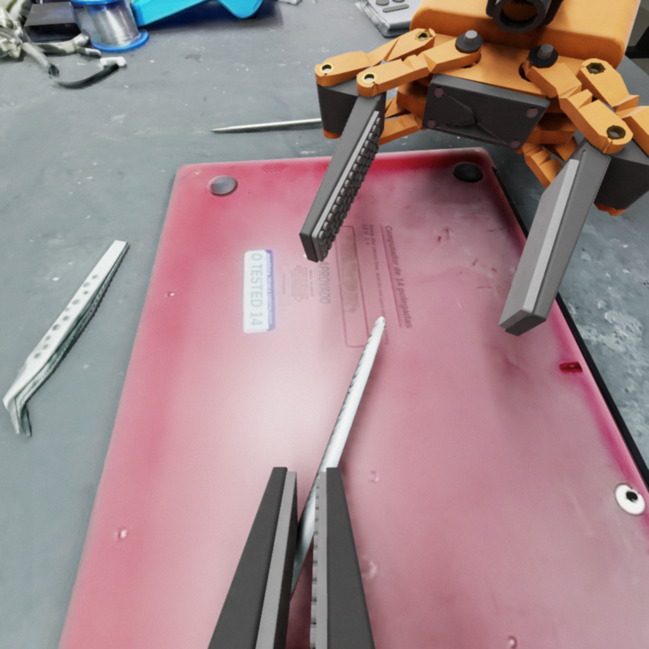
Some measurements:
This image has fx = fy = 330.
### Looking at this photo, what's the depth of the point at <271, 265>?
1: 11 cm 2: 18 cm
2

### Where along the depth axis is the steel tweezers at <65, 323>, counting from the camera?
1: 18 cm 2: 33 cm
1

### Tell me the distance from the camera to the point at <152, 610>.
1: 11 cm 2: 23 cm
1

